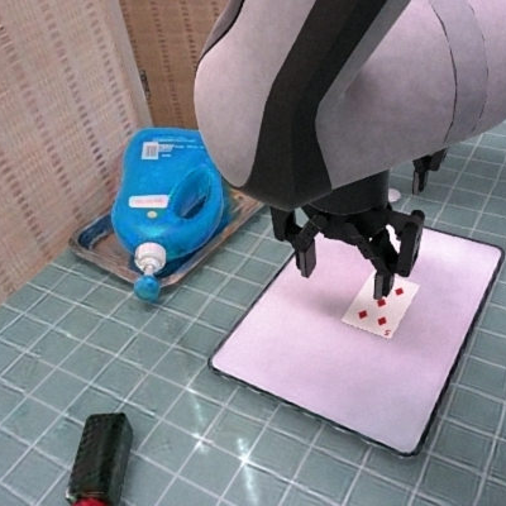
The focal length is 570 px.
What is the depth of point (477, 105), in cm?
28.6
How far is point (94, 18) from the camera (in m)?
0.73
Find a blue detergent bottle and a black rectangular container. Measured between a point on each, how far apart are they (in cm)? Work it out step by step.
Blue detergent bottle: at (180, 181), depth ≈ 72.4 cm
Black rectangular container: at (104, 445), depth ≈ 48.3 cm
Difference in the image plane ≈ 25.6 cm
Depth difference = 72.4 − 48.3 = 24.1 cm
Straight-line distance = √(difference in the image plane² + depth difference²) = √(25.6² + 24.1²) = 35.2 cm
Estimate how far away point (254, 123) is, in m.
0.24
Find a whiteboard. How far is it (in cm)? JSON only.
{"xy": [378, 406], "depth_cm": 52.4}
